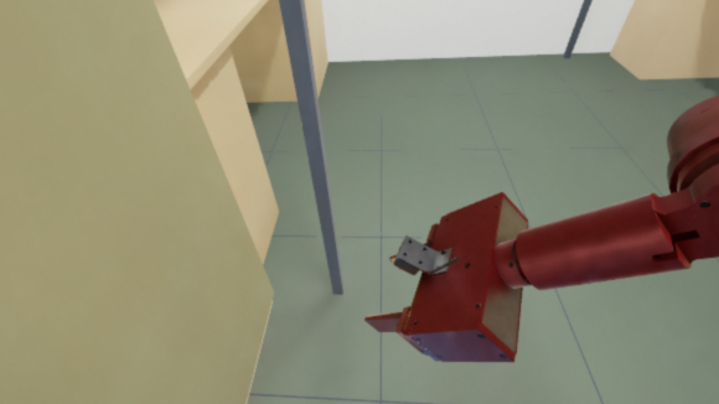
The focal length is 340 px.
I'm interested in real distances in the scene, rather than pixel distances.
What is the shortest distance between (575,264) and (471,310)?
0.243 feet

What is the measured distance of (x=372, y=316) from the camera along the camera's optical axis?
35.3 centimetres

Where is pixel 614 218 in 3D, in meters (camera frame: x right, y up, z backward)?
(0.158, -0.010, -0.209)

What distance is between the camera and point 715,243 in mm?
187

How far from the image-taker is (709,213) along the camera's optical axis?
18.2 cm

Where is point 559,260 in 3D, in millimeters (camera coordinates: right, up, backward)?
(137, -39, -228)

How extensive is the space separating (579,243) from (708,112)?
0.382ft

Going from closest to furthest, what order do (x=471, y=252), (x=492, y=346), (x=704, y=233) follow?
(x=704, y=233) → (x=492, y=346) → (x=471, y=252)

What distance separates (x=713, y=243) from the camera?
0.188 m

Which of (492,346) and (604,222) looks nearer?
(604,222)

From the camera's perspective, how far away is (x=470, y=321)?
0.783 feet

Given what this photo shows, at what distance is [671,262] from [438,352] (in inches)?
6.54

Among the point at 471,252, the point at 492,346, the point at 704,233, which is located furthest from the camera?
the point at 471,252

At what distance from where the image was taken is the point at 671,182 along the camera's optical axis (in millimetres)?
213

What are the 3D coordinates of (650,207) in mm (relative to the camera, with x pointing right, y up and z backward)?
(170, -3, -196)

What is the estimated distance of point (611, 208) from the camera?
0.707 feet

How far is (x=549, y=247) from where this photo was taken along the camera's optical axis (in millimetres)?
234

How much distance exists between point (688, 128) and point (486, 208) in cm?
14.4

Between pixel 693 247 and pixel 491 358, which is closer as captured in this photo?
pixel 693 247

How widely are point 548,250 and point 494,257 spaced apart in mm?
44

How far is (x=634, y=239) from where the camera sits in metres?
0.198

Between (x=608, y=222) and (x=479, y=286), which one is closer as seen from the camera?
(x=608, y=222)
